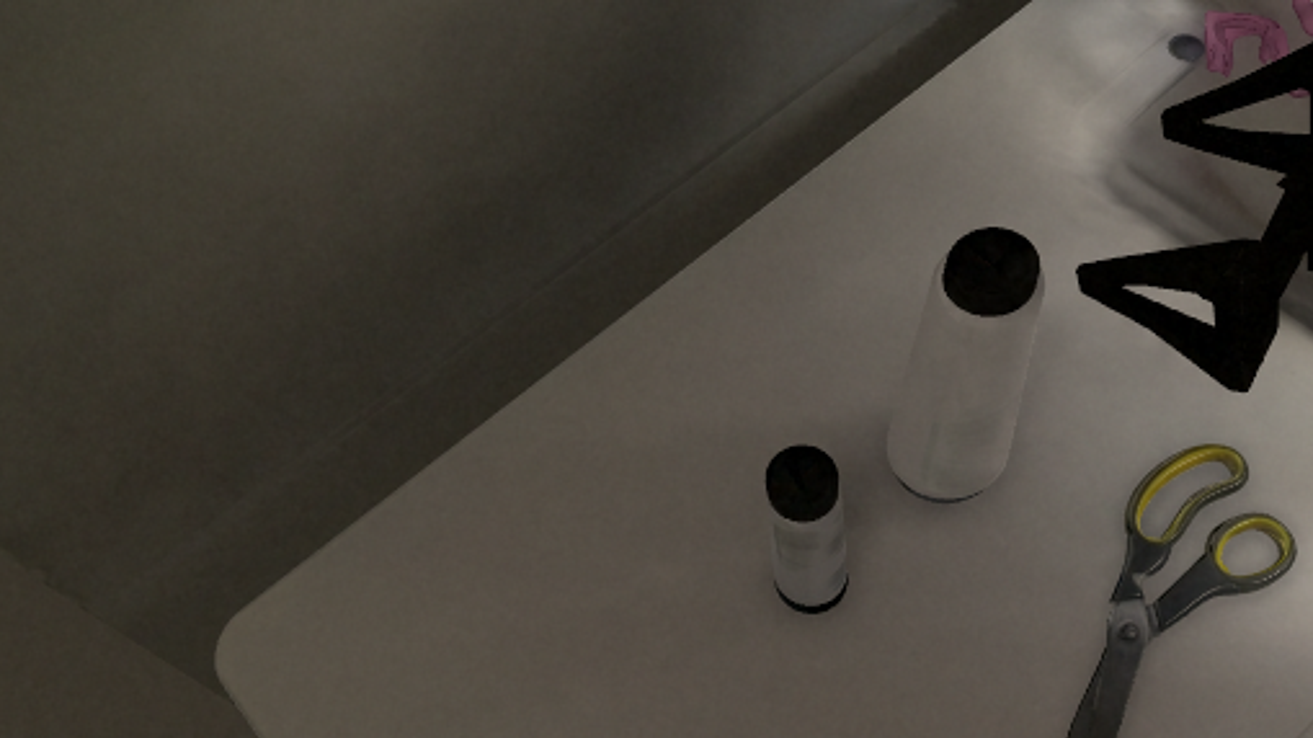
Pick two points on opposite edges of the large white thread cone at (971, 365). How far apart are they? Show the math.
Actual span ≈ 5.9 cm
Edge pixels: (910, 349), (1023, 380)
Apparent span = √((1023 − 910)² + (380 − 349)²) = 117 px
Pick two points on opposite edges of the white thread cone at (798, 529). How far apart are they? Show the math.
Actual span ≈ 3.7 cm
Edge pixels: (768, 532), (842, 526)
Apparent span = √((842 − 768)² + (532 − 526)²) = 74 px
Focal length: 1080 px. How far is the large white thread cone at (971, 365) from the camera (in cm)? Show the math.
Depth = focal length × actual span ÷ apparent span = 1080 × 5.9 ÷ 117 = 54.5 cm
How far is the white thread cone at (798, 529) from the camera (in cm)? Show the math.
Depth = focal length × actual span ÷ apparent span = 1080 × 3.7 ÷ 74 = 54.0 cm
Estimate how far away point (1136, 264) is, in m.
0.43
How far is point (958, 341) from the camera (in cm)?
51.6
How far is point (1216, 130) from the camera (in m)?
0.47
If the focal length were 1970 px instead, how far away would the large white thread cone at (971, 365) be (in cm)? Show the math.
Depth = focal length × actual span ÷ apparent span = 1970 × 5.9 ÷ 117 = 99.3 cm
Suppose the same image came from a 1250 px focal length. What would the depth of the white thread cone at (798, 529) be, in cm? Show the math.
Depth = focal length × actual span ÷ apparent span = 1250 × 3.7 ÷ 74 = 62.5 cm
